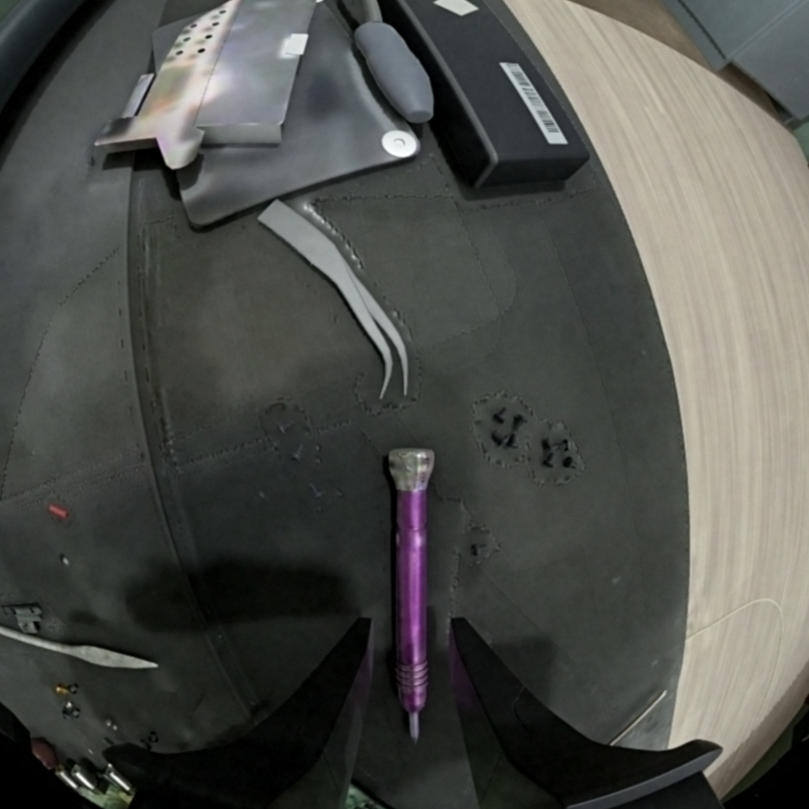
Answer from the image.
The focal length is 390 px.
- planar end effector move to the purple precision screwdriver at (412, 543): Right: 0.0in, then up: 1.0in
- required end effector move to reach the grey curved tweezers: Left: 1.4in, then up: 4.6in, then forward: 1.4in
- pre-approach gripper alignment for the silver metal bracket at (208, 102): Left: 2.8in, then up: 6.6in
- tool tip to the surface at (509, 366): 3.6in
- the surface at (351, 126) lateral displacement from the fingertips: Left: 0.9in
- gripper move toward the surface at (373, 34): Left: 0.6in, then up: 8.2in, then forward: 2.0in
